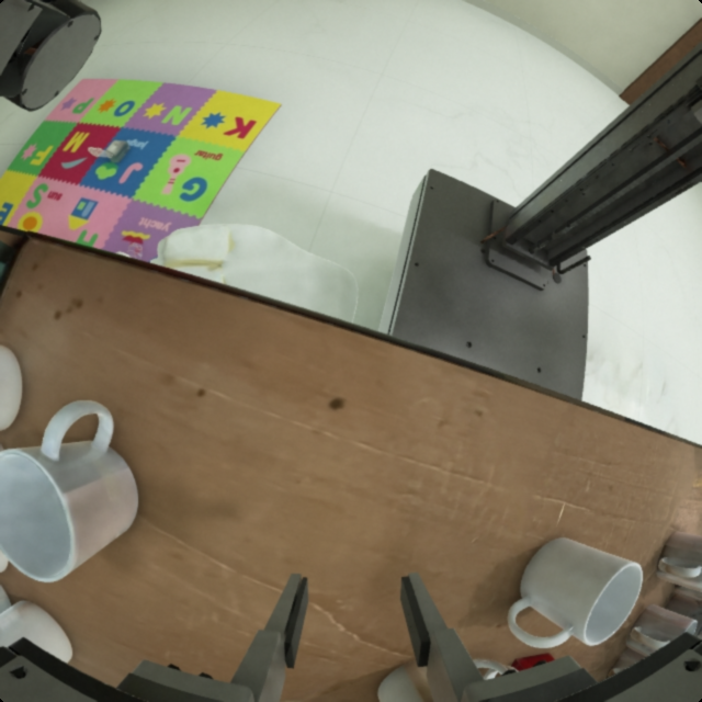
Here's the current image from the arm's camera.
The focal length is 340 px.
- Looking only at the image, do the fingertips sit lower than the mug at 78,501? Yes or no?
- Yes.
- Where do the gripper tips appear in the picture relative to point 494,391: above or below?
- In the picture, the gripper tips are below point 494,391.
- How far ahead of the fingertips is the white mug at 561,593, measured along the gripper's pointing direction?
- About 9.8 centimetres along the axis.
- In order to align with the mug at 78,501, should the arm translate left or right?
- I'm going with left.
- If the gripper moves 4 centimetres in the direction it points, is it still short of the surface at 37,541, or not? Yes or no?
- no
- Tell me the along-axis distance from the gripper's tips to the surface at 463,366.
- Close to 14.5 centimetres.
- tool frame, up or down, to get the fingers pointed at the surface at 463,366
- It's up.
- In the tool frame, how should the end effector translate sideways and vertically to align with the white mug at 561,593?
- Shift 17.9 centimetres right and 9.8 centimetres down.
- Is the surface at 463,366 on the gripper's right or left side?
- Pretty sure it's right.
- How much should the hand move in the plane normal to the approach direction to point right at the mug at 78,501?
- It's 15.4 centimetres left and 1.6 centimetres up.
